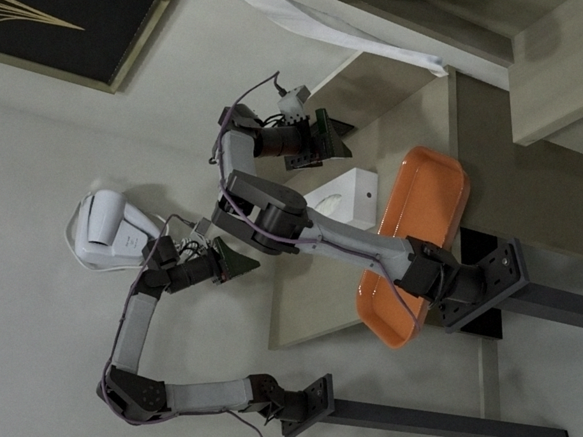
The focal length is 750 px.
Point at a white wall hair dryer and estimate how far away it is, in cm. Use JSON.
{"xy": [112, 205], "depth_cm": 179.0}
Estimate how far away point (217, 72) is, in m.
1.67
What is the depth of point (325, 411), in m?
1.60
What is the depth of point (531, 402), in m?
2.17
